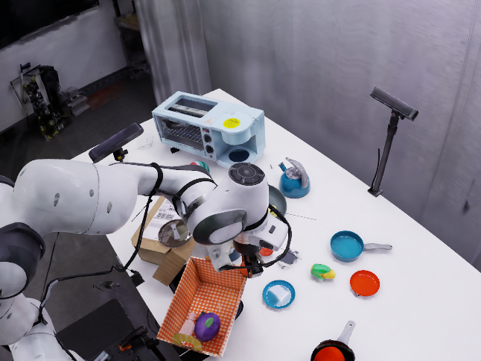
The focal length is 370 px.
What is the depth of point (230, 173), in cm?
67.5
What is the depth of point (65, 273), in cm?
218.0
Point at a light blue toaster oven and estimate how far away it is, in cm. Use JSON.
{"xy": [186, 112], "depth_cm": 148.9}
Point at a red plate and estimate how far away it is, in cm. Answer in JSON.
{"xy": [361, 283], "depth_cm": 107.3}
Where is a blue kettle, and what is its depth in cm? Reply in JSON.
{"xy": [298, 185], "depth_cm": 130.7}
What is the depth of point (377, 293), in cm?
104.3
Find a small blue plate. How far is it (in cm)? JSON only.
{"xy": [281, 292], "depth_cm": 108.7}
